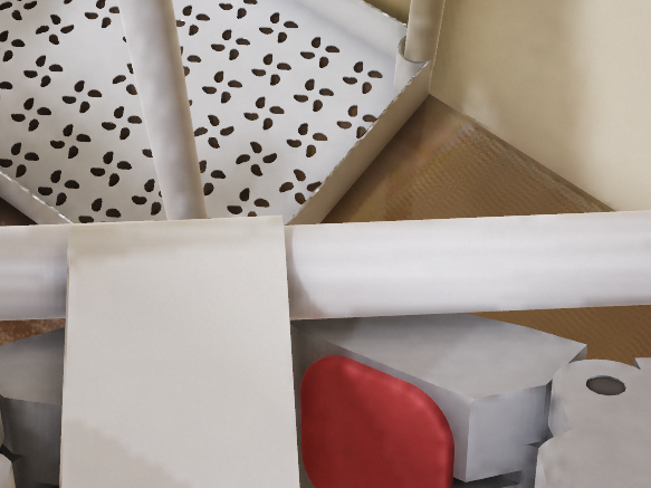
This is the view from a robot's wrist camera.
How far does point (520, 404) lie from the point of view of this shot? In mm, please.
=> 176
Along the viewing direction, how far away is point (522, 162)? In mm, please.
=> 583
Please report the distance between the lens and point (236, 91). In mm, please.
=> 597
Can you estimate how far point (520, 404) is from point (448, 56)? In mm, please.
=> 427
